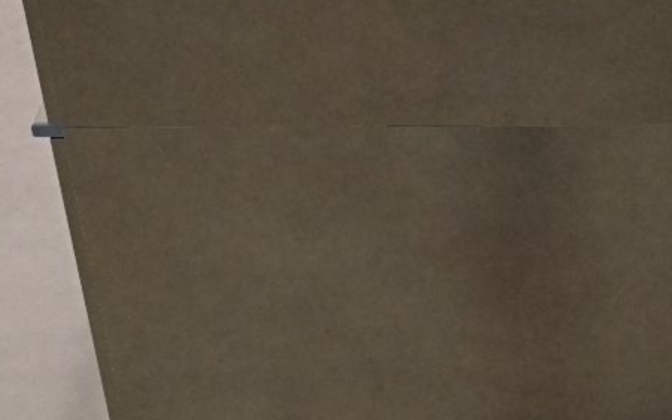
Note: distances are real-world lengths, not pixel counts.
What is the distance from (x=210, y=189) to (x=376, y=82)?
13.3cm

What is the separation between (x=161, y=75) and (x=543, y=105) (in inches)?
8.73

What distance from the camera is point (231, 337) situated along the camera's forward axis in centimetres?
157.1

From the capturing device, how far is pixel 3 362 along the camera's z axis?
216.0cm

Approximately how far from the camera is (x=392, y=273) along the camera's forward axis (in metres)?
1.521

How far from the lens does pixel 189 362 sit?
1589 mm

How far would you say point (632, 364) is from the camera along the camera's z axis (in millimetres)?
1537

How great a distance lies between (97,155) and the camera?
1499 millimetres

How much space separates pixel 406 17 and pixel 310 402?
0.303 metres

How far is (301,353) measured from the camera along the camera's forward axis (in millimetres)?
1571

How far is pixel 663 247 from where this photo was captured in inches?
58.25

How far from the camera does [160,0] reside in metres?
1.424

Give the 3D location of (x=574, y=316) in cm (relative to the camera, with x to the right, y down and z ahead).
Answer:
(14.4, 6.4, 152.1)

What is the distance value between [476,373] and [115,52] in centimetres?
30.8

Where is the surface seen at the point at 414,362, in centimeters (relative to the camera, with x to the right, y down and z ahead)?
(4.9, 9.5, 156.2)

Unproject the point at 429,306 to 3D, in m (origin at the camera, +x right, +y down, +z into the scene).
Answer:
(0.057, 0.059, 1.533)

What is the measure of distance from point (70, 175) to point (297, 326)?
0.171 m
